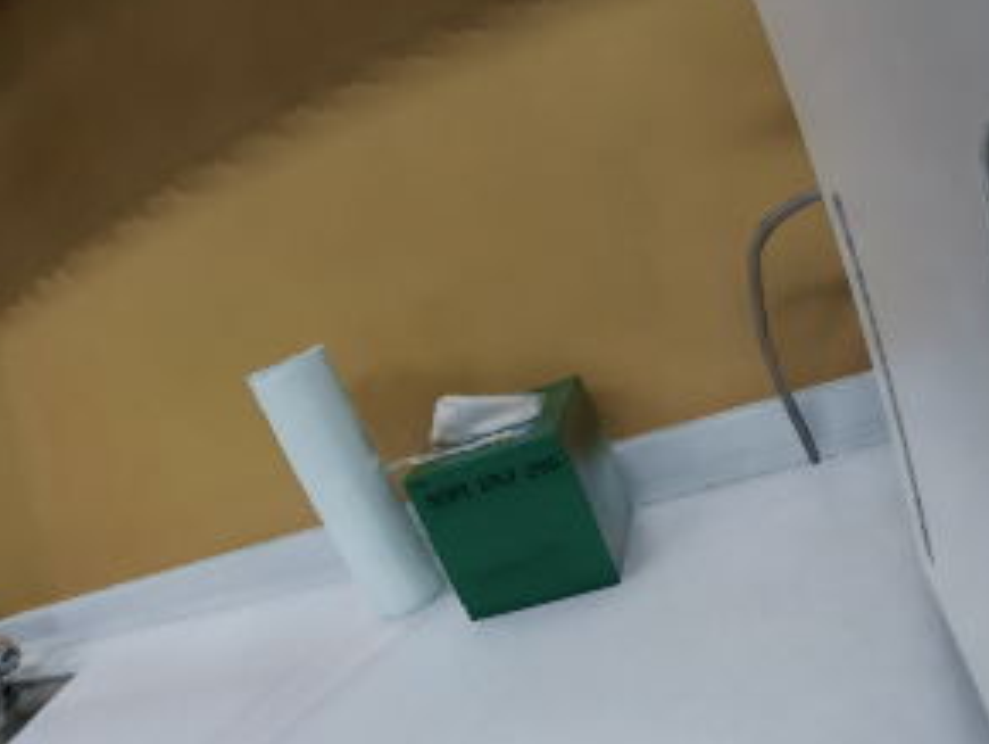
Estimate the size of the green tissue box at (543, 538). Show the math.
Real span ≈ 12.5 cm
Opposite edges: (489, 434), (574, 596)
Span in the image = √((574 − 489)² + (596 − 434)²) = 183 px
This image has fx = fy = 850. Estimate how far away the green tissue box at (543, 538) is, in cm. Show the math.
Depth = focal length × real span ÷ span in the image = 850 × 12.5 ÷ 183 = 58.1 cm
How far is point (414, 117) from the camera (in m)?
0.597
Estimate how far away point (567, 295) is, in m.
0.638
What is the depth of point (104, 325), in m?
0.735
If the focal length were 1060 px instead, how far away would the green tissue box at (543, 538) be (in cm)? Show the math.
Depth = focal length × real span ÷ span in the image = 1060 × 12.5 ÷ 183 = 72.4 cm
